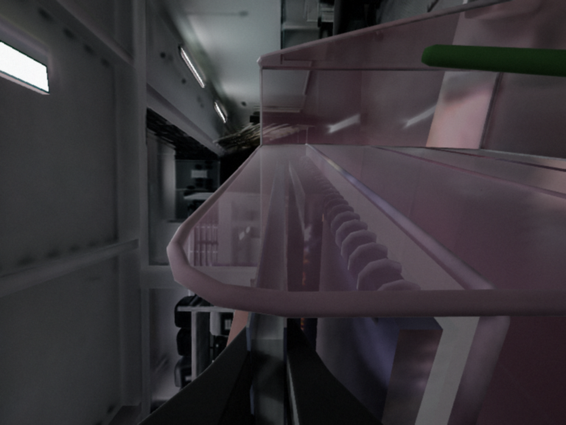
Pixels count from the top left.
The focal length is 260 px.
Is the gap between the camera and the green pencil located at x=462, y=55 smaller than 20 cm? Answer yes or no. Yes
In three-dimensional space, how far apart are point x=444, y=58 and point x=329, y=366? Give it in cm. 15.6 cm
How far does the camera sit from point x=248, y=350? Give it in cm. 5.9 cm
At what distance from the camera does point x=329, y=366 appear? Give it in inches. 4.5 in
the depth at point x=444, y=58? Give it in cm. 12.9 cm
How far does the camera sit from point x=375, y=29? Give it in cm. 17.5 cm
